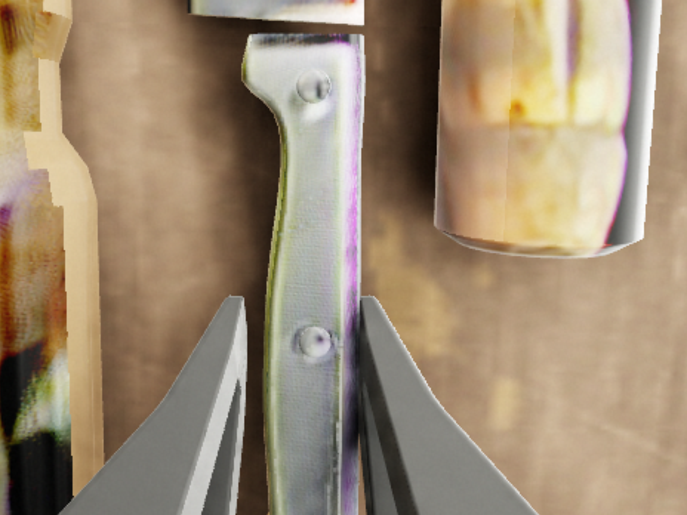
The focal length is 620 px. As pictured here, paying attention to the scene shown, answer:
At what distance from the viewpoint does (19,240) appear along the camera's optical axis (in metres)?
0.106

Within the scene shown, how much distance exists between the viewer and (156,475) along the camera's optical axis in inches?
2.93

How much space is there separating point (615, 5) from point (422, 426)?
2.74 inches

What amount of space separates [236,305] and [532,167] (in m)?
0.056

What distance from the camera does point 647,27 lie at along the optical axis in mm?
100

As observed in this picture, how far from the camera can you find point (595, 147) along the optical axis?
100mm

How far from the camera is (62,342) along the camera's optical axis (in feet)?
0.372

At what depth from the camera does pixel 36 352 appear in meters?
0.111

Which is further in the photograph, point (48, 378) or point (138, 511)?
point (48, 378)

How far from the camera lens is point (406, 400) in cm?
9.0

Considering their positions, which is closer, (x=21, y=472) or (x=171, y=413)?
(x=171, y=413)

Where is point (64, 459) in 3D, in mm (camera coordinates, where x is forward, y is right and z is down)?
(117, -53, 38)

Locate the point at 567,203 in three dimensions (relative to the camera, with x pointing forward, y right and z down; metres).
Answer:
(0.101, 0.036, -0.009)

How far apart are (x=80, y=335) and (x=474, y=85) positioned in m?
0.085

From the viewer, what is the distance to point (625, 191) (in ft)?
0.340

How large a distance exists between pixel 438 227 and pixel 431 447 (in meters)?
0.048
